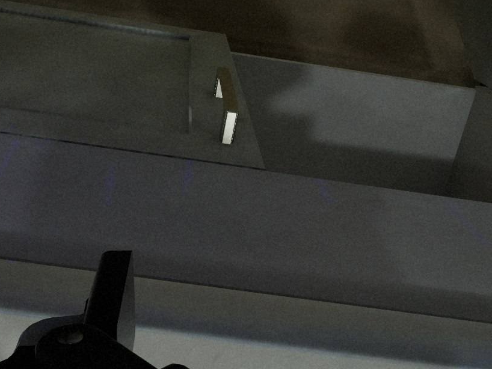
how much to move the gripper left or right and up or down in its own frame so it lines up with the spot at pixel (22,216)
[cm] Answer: Left 12.2 cm, then down 6.1 cm
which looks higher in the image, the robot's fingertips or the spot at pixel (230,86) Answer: The spot at pixel (230,86)
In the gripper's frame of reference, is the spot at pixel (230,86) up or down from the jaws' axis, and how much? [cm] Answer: Down 2.9 cm
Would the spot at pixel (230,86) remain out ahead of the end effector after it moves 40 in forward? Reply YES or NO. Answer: NO
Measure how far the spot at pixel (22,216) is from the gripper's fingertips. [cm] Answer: Around 23.6 cm
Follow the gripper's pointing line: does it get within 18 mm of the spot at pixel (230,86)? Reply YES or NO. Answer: NO
